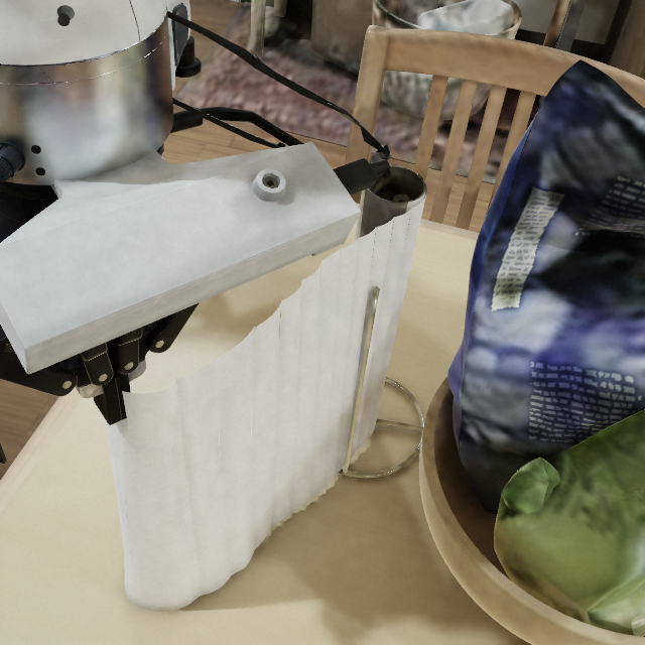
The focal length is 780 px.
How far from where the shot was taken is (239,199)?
280 millimetres

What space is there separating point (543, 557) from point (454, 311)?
37.5 cm

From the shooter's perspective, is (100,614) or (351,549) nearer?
(100,614)

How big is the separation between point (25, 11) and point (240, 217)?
0.09 metres

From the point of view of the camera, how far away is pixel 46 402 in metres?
1.71

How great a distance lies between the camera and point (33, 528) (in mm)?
651

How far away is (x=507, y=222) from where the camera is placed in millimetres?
539

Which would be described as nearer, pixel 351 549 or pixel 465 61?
pixel 351 549

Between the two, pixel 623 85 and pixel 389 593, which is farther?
pixel 623 85

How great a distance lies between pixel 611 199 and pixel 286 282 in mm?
459

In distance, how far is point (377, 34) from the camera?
1.16 m

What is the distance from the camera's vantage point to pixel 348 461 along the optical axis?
69.8 cm

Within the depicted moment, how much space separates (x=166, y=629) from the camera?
60.1cm

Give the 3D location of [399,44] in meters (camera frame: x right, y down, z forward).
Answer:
(0.116, -0.417, 1.168)

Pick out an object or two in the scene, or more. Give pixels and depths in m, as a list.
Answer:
- metal paper towel holder [346,466]: 0.703 m
- wooden chair [525,74]: 1.164 m

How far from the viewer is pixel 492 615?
0.55 meters

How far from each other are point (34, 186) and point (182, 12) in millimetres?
109

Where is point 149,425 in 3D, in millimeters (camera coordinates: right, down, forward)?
(-97, 58, 437)
